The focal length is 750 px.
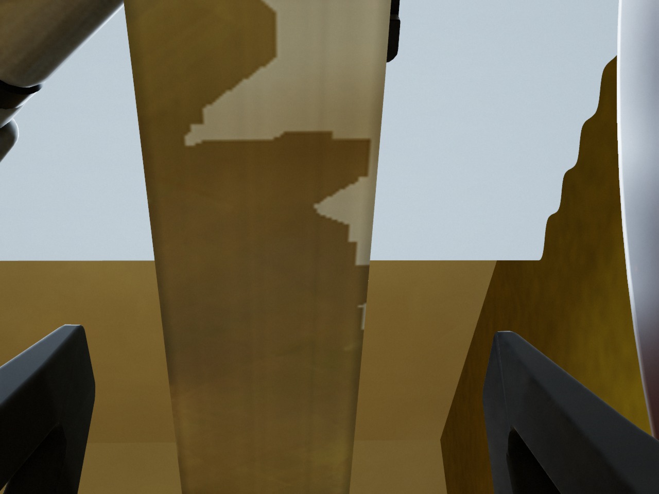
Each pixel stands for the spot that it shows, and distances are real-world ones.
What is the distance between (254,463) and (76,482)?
29 millimetres

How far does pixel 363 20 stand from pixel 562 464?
55 mm

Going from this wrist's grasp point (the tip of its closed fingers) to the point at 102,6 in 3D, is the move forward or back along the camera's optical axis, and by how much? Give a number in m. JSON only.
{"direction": "forward", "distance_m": 0.333}

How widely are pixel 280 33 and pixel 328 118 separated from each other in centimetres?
1.2

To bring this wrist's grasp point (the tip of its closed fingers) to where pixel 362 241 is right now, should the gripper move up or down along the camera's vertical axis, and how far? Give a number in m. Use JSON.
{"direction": "up", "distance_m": 0.018}

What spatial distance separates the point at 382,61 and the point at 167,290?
1.67 inches

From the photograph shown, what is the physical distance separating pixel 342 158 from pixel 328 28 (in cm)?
1.6

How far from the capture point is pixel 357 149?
91 mm

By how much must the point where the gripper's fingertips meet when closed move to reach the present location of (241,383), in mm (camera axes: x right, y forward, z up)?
(-7, -2, -3)

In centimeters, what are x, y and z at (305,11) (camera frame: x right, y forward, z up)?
(-0.3, 8.2, 2.6)

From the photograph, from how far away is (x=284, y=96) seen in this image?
87 mm

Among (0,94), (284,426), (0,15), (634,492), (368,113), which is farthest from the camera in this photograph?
(0,94)

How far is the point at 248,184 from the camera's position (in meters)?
0.093

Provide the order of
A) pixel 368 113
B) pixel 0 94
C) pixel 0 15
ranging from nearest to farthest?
pixel 368 113, pixel 0 15, pixel 0 94

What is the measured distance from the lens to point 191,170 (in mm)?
92

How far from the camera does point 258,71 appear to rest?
0.085 m

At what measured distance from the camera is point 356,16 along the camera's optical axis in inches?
3.24

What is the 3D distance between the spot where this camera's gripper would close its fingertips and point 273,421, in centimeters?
1.1

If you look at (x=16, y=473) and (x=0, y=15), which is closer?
(x=16, y=473)

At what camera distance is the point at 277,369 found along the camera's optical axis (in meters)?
0.112

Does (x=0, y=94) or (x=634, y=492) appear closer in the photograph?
(x=634, y=492)

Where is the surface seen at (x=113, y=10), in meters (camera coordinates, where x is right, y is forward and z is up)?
(-0.133, 0.458, 0.145)

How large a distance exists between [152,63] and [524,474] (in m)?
0.072

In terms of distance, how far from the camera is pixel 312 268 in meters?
0.101

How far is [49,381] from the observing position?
3.75 inches

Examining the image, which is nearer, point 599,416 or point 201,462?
point 599,416

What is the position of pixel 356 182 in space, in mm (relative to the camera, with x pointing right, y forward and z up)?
(3, 94, 8)
